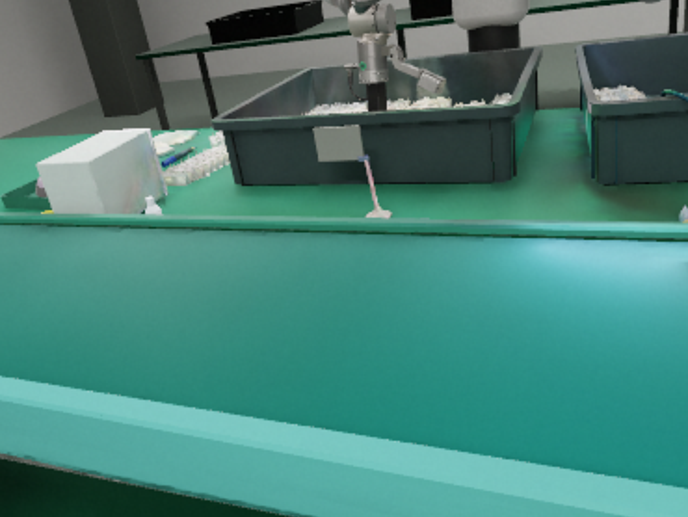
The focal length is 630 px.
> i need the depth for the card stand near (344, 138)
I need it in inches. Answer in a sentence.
From the viewpoint of this photo, the card stand near (344, 138) is 41.5 in away.
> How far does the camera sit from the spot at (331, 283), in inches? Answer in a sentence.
Looking through the camera, the spot at (331, 283) is about 32.5 in away.
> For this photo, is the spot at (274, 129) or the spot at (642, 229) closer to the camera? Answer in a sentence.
The spot at (274, 129) and the spot at (642, 229) differ in depth, and the closer of them is the spot at (642, 229).
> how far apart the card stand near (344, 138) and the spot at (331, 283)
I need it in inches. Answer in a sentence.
The distance separating the card stand near (344, 138) and the spot at (331, 283) is roughly 12.9 in.
